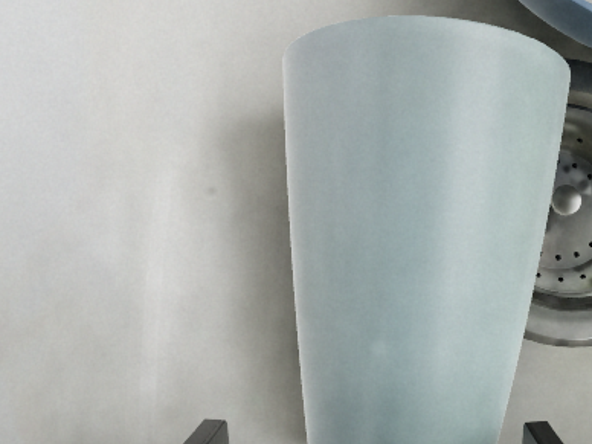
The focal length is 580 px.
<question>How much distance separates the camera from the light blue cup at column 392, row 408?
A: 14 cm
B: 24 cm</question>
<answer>A</answer>
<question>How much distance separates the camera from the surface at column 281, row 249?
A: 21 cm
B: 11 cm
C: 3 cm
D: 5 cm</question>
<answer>A</answer>
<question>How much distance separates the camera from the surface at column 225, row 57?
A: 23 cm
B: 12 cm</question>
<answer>A</answer>
